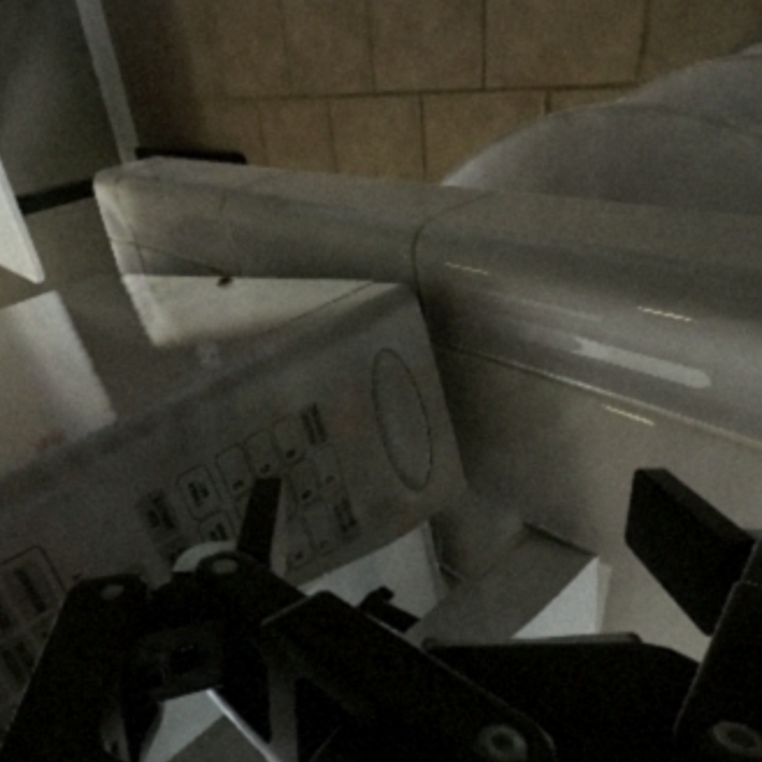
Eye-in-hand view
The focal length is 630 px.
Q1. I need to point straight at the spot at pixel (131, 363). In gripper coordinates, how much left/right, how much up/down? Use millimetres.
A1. 113 mm left and 10 mm up

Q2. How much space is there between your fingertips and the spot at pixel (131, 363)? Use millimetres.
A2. About 147 mm

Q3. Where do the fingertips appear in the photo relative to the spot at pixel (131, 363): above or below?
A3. Below

